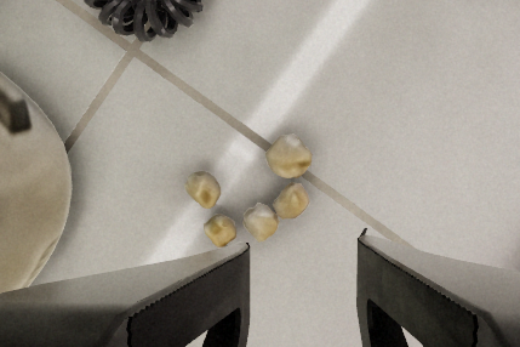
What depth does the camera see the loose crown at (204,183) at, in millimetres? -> 162 millimetres.
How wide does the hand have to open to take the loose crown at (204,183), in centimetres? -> 1.4 centimetres.
